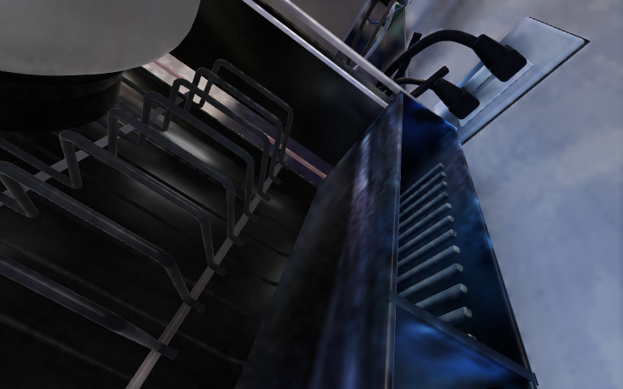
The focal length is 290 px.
is pixel <264, 250> closer than 10 cm to the camera -> no
please estimate depth for pixel <159, 207> -> 21.7 cm
Tell me if pixel <184, 189> is farther away than pixel <590, 90>. -> yes
Tell me the distance between the camera and pixel <619, 305>. -> 10.5 cm
Need depth of pixel <512, 263> from the camera. -> 15.2 cm
Guess how far pixel <595, 295> is from the lens. -> 11.3 cm
